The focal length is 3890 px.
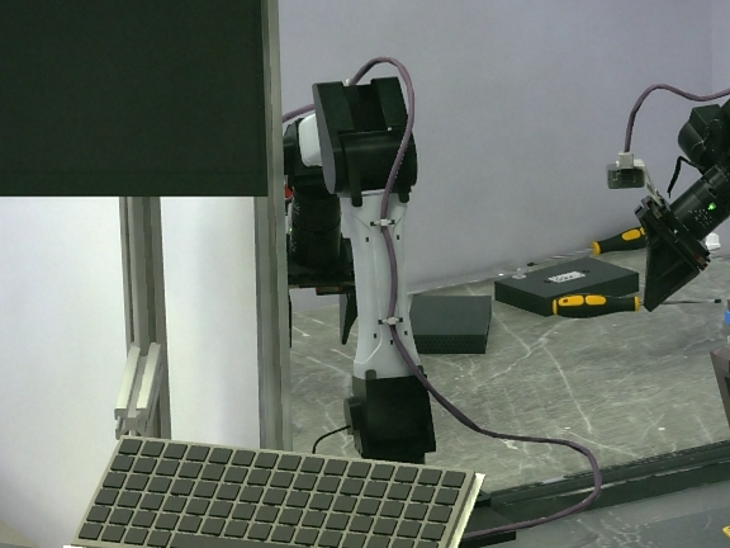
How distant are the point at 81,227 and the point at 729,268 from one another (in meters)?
1.265

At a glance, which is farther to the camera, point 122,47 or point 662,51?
point 662,51

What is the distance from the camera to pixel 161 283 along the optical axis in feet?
11.971

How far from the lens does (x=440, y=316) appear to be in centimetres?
478.3

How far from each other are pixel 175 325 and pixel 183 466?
497mm

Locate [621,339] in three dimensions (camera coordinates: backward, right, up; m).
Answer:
(-4.757, 0.314, -0.080)

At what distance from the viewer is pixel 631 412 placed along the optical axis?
4490 mm

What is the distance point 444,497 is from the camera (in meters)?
3.276

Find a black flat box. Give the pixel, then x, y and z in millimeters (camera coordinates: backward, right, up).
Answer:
[450,327], at (-4737, 104, -66)

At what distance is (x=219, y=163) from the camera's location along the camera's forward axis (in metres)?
3.484

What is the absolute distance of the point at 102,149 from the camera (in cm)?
349.2

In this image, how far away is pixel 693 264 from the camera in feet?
15.080

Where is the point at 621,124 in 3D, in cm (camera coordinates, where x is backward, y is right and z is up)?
(-508.9, 33.6, 19.5)

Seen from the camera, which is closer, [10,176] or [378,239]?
[10,176]

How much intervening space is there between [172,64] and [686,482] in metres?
1.027

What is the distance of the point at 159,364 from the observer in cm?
362.7

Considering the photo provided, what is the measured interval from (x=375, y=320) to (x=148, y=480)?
76.8 cm

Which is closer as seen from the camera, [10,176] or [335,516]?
[335,516]
